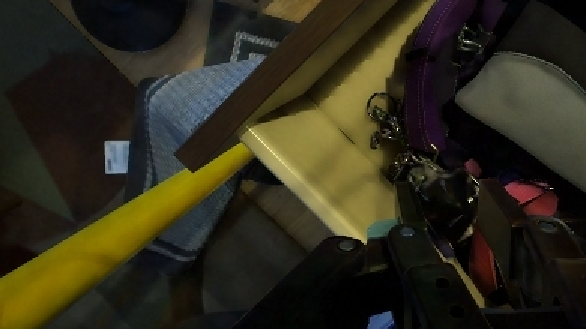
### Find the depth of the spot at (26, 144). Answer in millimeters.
That's 1447 millimeters.

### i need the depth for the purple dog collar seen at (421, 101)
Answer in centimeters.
Roughly 32.1 centimeters.

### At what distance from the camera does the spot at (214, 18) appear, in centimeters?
117.2 centimeters.

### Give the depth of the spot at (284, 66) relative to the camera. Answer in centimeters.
About 21.5 centimeters.

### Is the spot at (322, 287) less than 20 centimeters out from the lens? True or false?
true

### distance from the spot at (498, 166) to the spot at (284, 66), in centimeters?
Somewhere around 22.7 centimeters.

